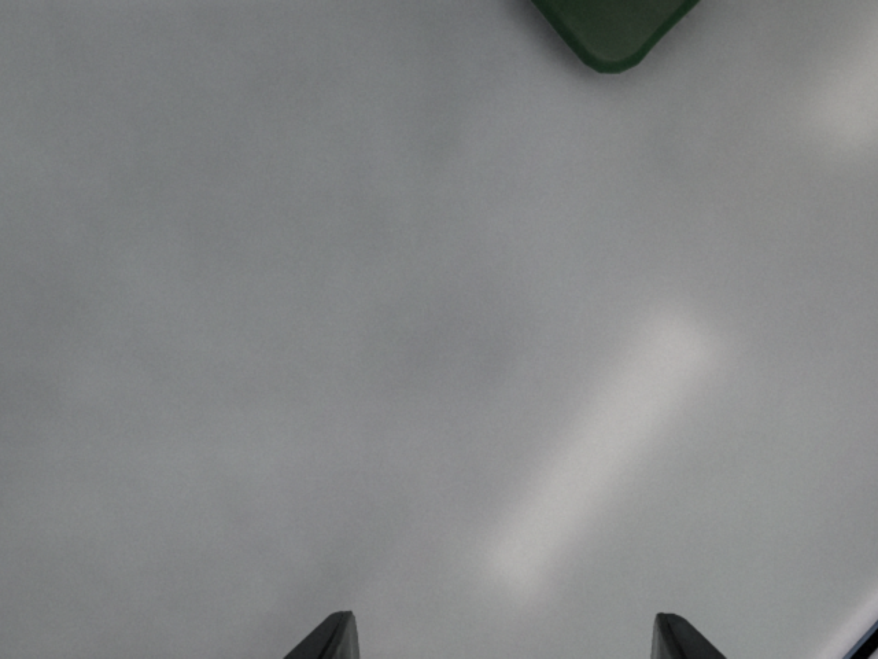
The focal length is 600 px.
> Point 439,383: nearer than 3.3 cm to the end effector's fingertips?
No.
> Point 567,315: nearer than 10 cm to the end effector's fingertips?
Yes.
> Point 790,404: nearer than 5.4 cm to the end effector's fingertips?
No.
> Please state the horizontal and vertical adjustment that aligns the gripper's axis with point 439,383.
Left by 1.4 cm, up by 1.8 cm.
